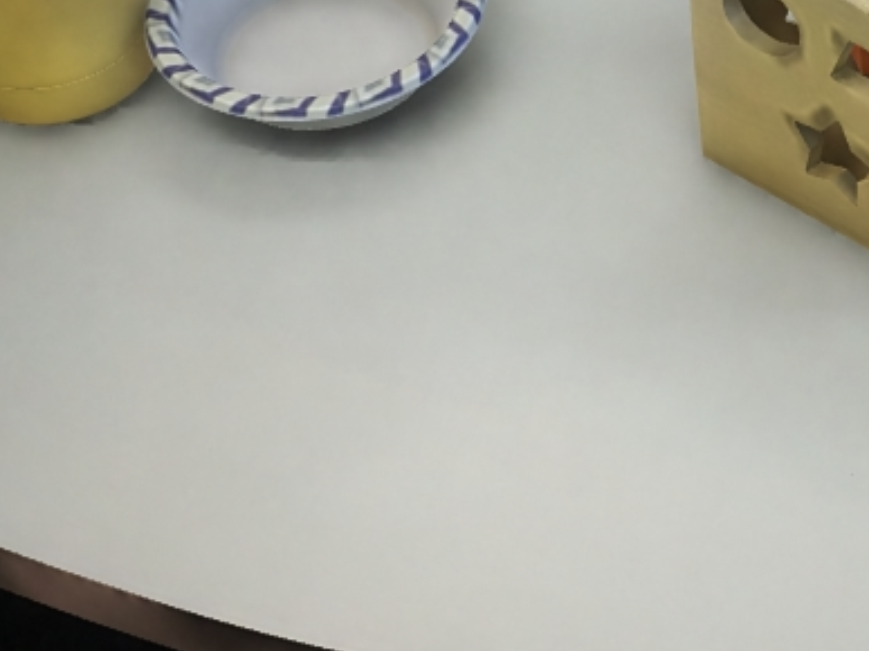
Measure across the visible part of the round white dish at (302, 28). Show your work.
Real size: about 15.1 cm
Edges: (145, 10), (485, 10)
Size in pixels = 485 - 145 = 340 px
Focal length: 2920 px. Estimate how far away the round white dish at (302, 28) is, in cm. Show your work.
Distance from the camera = focal length * real size / size in pixels = 2920 * 15.1 / 340 = 129.7 cm
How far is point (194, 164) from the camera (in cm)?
126.6
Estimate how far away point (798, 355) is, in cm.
115.7
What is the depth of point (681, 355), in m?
1.16
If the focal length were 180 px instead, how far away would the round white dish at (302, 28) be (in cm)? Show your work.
Distance from the camera = focal length * real size / size in pixels = 180 * 15.1 / 340 = 8.0 cm
